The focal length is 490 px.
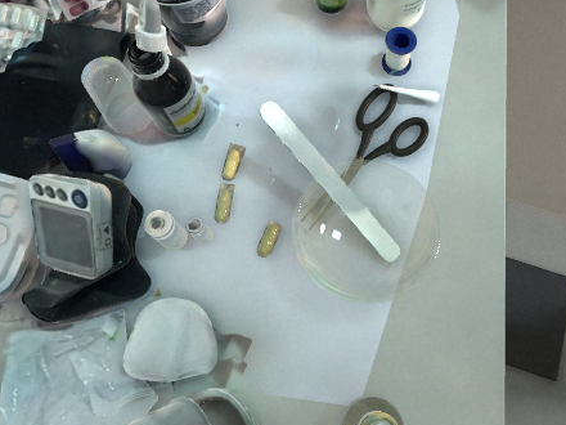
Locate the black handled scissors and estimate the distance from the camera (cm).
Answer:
(383,150), 44.1 cm

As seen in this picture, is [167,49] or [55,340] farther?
[167,49]

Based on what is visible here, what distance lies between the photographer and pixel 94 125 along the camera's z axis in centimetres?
47.7

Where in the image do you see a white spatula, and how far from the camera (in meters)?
[371, 232], 0.405 meters

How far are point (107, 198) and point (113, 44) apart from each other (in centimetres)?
18.9

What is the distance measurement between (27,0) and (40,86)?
11.0 centimetres

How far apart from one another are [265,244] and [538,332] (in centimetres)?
69.9

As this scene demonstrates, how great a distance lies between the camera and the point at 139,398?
0.40 metres

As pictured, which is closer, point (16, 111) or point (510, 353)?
point (16, 111)

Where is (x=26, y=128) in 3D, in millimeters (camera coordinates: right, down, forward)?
(-234, -78, 469)

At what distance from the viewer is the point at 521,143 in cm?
121.6

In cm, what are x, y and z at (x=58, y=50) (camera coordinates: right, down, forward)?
(-21.8, -15.9, 49.4)

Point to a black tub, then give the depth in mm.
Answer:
[201, 30], 482 mm

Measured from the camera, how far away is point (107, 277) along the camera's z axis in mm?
422

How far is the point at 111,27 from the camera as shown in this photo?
513mm

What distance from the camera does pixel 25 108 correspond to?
0.47m

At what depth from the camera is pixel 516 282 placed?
912mm

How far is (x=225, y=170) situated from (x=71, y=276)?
153 millimetres

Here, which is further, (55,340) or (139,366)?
(55,340)

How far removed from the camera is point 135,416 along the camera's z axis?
39.4 centimetres
